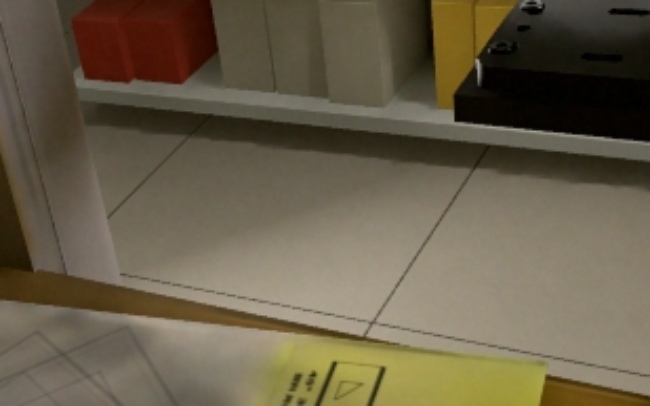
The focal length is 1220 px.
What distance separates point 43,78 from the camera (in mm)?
401

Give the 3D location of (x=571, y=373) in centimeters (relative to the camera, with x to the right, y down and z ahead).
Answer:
(34.4, 24.3, 179.1)

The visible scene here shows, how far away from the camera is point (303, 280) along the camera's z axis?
2.048 metres

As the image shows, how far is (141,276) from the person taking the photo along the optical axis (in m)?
2.106

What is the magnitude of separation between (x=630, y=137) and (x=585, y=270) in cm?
156.9

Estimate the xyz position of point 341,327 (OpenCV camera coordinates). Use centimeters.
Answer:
(2.5, 19.5, 193.1)

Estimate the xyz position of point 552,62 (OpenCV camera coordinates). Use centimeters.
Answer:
(8.3, -5.2, 47.3)

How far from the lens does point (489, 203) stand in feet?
7.193

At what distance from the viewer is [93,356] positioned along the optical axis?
0.364 metres

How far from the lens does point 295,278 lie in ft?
6.742

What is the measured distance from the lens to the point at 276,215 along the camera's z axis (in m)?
2.230

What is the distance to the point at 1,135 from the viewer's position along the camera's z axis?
0.386m

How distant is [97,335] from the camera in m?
0.372
